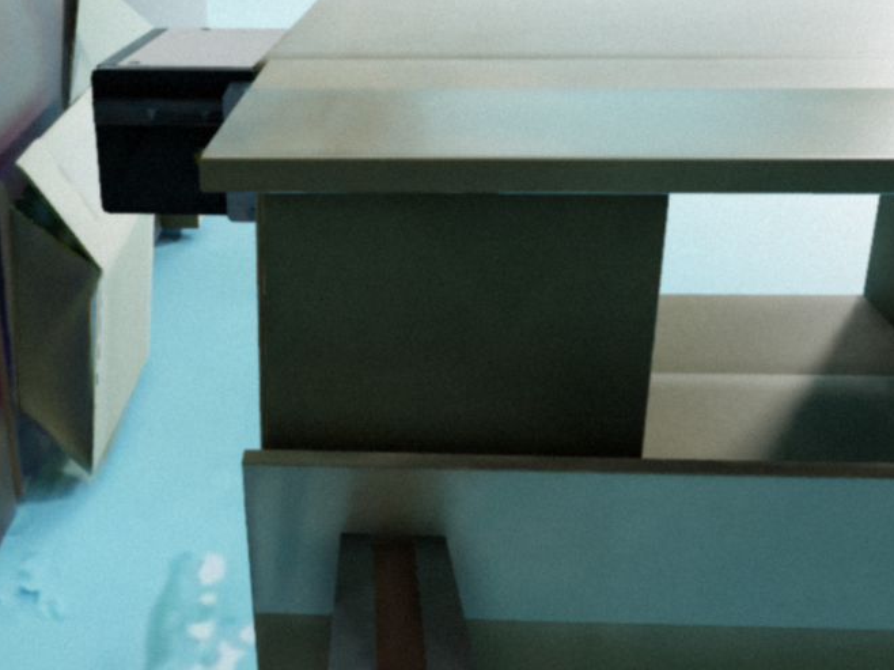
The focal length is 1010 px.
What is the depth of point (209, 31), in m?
0.35
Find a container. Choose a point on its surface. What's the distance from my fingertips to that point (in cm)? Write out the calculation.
Where the fingertips would meet: at (391, 590), depth ≈ 12.3 cm
Container: at (80, 347), depth ≈ 62.6 cm
Forward = object depth - fingertip depth = 62.6 - 12.3 = 50.3 cm
Right of the fingertips ≈ -17.0 cm
Down from the fingertips ≈ 2.6 cm
Total distance = √(forward² + right² + down²) = √(50.3² + (-17.0)² + 2.6²) = 53.2 cm
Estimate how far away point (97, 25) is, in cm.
79.7
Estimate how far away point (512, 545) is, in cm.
12.0
